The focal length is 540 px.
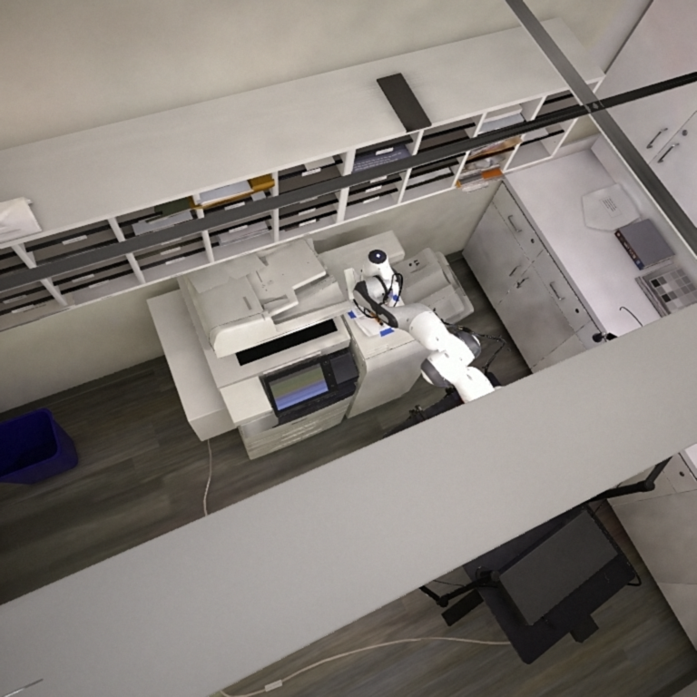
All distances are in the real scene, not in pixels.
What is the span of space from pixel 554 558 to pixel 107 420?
7.860 ft

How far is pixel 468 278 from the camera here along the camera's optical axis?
367.5cm

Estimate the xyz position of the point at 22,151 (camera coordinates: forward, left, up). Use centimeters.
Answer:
(155.1, 93.0, 56.3)

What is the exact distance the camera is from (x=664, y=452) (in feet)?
2.791

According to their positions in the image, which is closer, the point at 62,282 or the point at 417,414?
the point at 62,282

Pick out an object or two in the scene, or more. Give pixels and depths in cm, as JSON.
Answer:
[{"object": "copier component", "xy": [289, 277], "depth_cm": 213.8}, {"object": "waste bin", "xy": [46, 446], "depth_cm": 298.0}, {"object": "cabinet door", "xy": [493, 243], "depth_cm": 325.8}, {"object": "drawer", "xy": [502, 196], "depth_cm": 301.7}]

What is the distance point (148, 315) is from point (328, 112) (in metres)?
1.449

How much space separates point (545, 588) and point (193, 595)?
1.763m

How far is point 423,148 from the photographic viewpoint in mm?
1902

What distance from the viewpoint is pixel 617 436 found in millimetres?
853

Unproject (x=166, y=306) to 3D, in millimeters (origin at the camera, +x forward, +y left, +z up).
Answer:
(2378, 796, 184)

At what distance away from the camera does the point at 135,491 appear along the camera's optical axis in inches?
115.87

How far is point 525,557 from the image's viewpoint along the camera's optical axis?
2102 millimetres

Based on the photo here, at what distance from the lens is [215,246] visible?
6.188 ft

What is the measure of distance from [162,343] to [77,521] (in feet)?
4.100

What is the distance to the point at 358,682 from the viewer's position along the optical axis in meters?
2.716

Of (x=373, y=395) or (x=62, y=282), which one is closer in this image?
(x=62, y=282)

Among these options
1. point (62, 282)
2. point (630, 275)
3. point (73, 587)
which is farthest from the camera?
point (630, 275)
